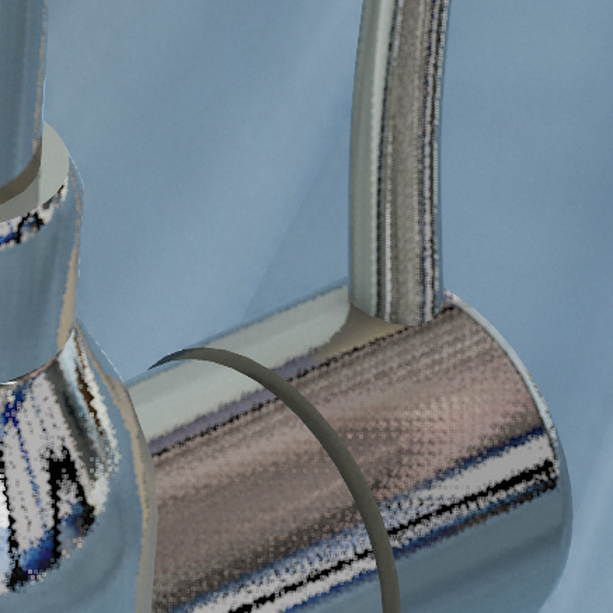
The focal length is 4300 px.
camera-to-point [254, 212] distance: 0.613 m
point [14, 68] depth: 0.374 m
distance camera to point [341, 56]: 0.655 m
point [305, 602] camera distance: 0.427 m
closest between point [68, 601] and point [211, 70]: point [68, 601]
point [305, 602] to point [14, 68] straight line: 0.077 m
